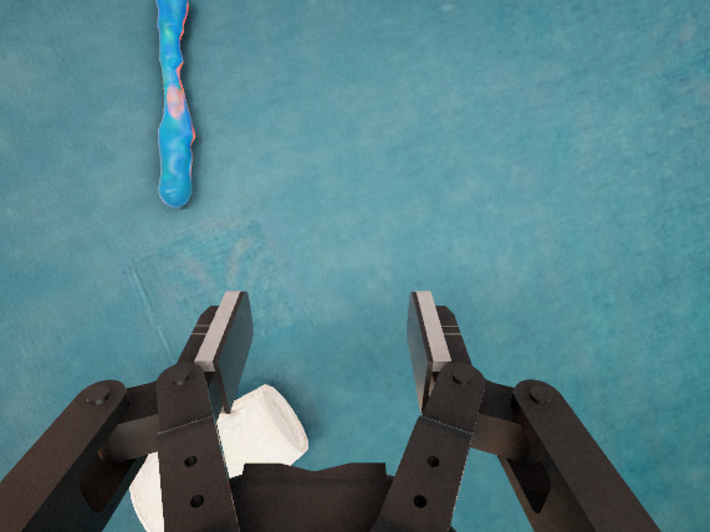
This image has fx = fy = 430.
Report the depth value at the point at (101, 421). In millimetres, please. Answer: I'd estimate 99 mm.
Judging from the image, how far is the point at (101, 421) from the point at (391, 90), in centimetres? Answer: Best guess: 24.8 cm.
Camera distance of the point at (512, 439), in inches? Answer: That's 4.3 in.
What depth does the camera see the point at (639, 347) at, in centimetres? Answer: Its depth is about 31.1 cm.
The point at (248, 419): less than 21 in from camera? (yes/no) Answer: yes
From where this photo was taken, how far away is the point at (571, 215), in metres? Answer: Looks like 0.294 m.
